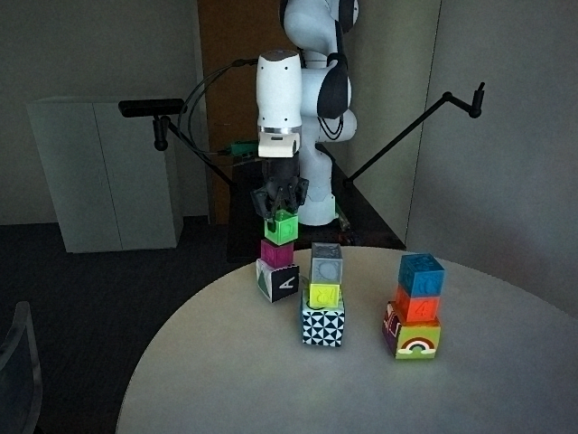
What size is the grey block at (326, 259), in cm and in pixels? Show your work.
Physical span ≈ 7.5 cm
Edge pixels: (326, 243), (326, 283)
Span in pixels = 283 - 243 = 40 px
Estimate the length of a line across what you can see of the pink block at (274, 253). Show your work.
Physical span ≈ 7.4 cm
Edge pixels: (261, 253), (293, 253)
Span in pixels = 293 - 261 = 32 px
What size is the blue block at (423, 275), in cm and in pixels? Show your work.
Physical span ≈ 8.3 cm
Edge pixels: (398, 277), (444, 274)
Span in pixels = √((444 - 398)² + (277 - 274)²) = 46 px
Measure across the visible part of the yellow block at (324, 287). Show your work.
Physical span ≈ 5.6 cm
Edge pixels: (308, 287), (339, 287)
Span in pixels = 339 - 308 = 31 px
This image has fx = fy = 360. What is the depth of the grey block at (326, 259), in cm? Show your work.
Distance = focal length · physical span / span in pixels = 360 · 7.5 / 40 = 67.5 cm
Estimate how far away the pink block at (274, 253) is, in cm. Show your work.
Distance = focal length · physical span / span in pixels = 360 · 7.4 / 32 = 83.2 cm
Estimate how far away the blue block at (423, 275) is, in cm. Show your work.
Distance = focal length · physical span / span in pixels = 360 · 8.3 / 46 = 65.0 cm
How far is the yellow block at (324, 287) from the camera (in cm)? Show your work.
Distance = focal length · physical span / span in pixels = 360 · 5.6 / 31 = 65.0 cm
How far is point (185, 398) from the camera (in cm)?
59.7
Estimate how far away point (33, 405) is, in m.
0.935
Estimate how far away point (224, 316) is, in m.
0.784
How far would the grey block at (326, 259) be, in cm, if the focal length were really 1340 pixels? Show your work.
Distance = focal length · physical span / span in pixels = 1340 · 7.5 / 40 = 251.2 cm
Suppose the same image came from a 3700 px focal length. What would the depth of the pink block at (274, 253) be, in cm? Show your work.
Distance = focal length · physical span / span in pixels = 3700 · 7.4 / 32 = 855.6 cm
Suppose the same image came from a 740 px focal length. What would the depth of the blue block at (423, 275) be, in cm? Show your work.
Distance = focal length · physical span / span in pixels = 740 · 8.3 / 46 = 133.5 cm
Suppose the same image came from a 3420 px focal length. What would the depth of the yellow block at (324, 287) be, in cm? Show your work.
Distance = focal length · physical span / span in pixels = 3420 · 5.6 / 31 = 617.8 cm
